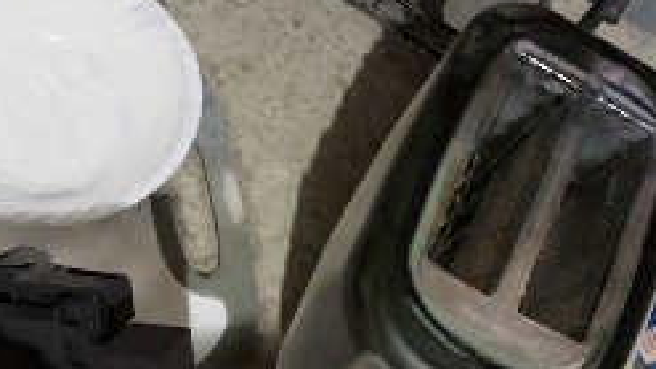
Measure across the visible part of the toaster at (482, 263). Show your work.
Real size ≈ 16.4 cm
Edge pixels: (353, 199), (636, 340)
Size in pixels = √((636 - 353)² + (340 - 199)²) = 316 px
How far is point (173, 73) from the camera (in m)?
0.621
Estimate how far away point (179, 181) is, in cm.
64.1
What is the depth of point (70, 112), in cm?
62.2
